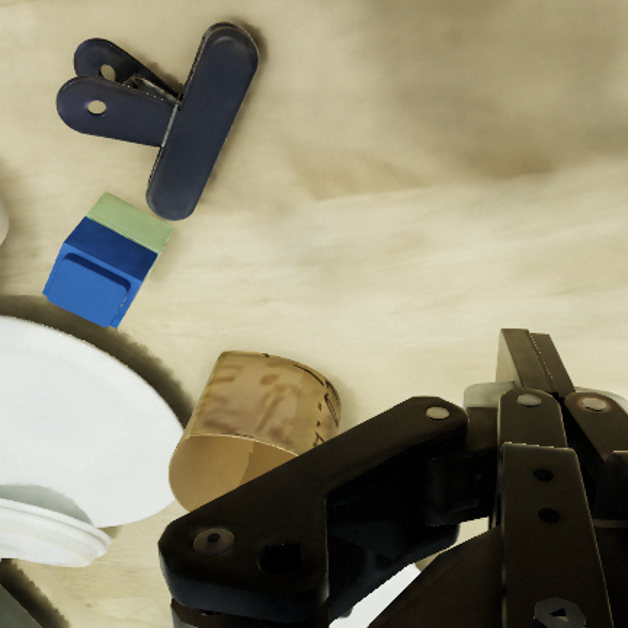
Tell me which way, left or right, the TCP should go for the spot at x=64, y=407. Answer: Left
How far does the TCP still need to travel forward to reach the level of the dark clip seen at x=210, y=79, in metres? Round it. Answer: 0.09 metres
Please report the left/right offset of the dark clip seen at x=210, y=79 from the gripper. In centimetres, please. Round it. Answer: 10 centimetres to the left
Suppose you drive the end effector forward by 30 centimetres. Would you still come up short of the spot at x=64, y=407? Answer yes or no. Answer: No
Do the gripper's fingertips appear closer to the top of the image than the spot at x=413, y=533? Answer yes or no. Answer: Yes
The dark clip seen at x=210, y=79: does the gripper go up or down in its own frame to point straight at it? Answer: Up
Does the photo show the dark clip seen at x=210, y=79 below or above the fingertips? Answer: Above
